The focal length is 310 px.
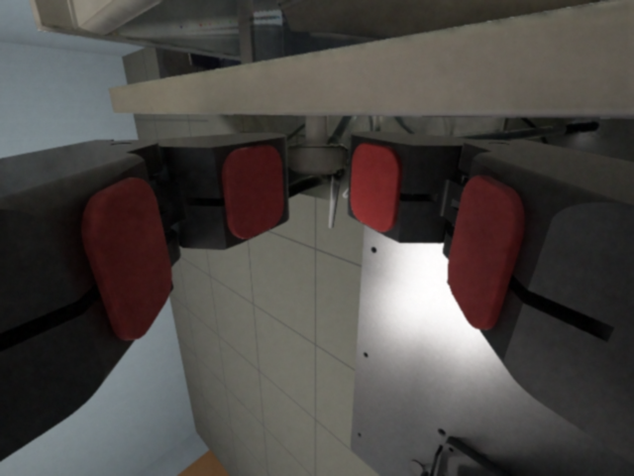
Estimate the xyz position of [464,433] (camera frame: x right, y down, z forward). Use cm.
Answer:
(20.8, 27.7, 43.6)

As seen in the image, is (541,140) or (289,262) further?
(289,262)

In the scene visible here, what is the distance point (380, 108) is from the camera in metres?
0.069

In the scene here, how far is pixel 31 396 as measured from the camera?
0.052 meters

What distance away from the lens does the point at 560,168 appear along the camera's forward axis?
6.6 centimetres

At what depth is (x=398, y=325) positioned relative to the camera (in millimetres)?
466

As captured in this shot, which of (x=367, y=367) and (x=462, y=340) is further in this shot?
(x=367, y=367)

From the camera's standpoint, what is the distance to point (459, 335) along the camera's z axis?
15.82 inches

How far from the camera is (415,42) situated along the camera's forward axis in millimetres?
61

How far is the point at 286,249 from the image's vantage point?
1.295 m

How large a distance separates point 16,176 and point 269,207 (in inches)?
3.11

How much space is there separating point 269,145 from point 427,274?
34.3 centimetres

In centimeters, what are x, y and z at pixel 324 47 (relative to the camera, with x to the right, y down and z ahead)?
(0.5, -12.2, 19.7)

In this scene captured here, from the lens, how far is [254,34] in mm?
209

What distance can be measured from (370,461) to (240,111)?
70.2 centimetres

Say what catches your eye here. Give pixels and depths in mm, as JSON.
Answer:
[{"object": "long beige slab", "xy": [491, 67], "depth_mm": 53}]

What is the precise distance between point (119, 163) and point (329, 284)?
44.00 inches

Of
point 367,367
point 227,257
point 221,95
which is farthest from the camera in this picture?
point 227,257
